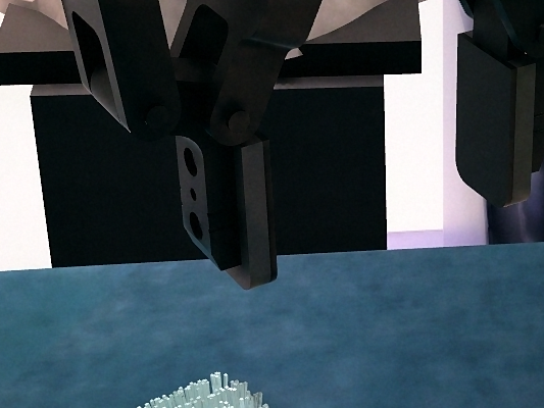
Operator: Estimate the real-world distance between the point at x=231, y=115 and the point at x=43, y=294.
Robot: 0.246 meters
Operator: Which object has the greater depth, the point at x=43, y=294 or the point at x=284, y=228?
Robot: The point at x=284, y=228
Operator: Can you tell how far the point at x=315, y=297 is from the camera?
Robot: 0.601 meters
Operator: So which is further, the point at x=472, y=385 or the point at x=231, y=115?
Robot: The point at x=472, y=385
